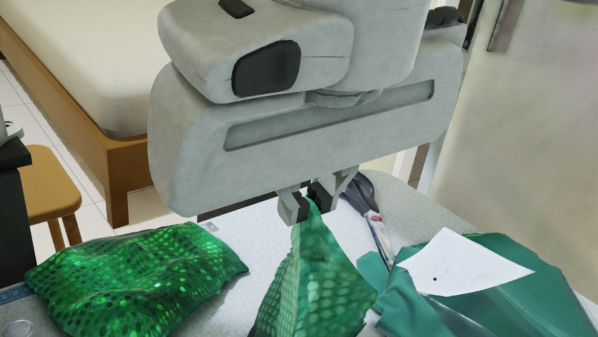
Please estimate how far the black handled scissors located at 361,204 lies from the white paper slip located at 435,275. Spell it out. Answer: eighteen centimetres
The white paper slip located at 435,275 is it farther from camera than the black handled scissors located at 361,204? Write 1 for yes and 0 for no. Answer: 0
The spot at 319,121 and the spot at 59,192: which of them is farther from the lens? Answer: the spot at 59,192
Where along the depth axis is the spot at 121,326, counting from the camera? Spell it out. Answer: forty-three centimetres
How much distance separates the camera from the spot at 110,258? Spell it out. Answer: fifty-three centimetres
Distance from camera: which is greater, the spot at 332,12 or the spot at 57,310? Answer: the spot at 57,310
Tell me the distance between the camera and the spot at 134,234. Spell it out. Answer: fifty-nine centimetres
